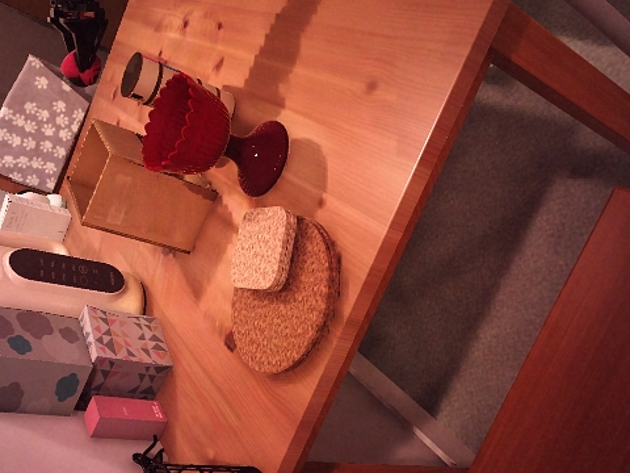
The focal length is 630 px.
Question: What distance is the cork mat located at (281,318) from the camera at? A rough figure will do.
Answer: 29 inches

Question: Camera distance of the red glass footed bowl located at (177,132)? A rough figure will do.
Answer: 33 inches

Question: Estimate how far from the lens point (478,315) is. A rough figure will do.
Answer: 57 inches

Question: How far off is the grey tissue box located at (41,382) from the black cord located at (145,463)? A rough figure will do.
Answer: 7 inches

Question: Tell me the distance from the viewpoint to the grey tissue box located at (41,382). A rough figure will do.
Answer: 33 inches

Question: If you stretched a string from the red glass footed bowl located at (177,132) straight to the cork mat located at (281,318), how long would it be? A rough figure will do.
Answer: 12 inches

